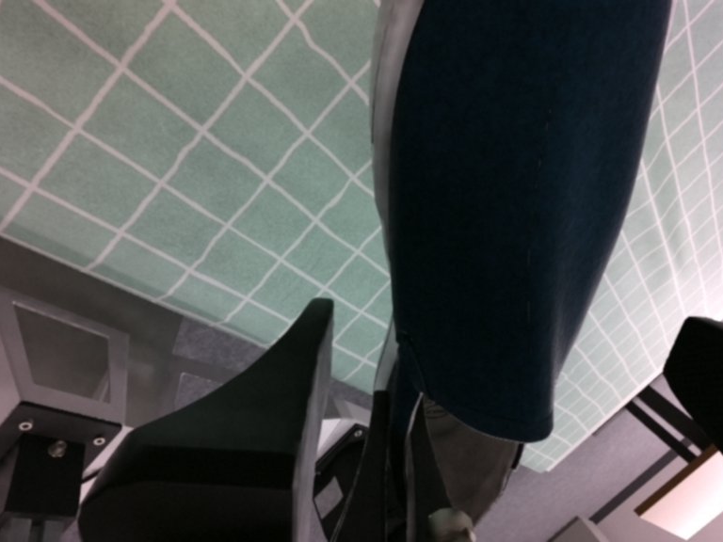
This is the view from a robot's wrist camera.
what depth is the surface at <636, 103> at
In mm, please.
117 millimetres

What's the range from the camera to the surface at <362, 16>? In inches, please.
9.5 inches

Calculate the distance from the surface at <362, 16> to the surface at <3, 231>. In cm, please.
23.5 centimetres

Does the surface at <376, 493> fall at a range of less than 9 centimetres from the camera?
nope

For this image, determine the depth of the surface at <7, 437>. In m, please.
0.289 metres

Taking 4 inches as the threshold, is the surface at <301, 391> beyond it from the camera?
nope

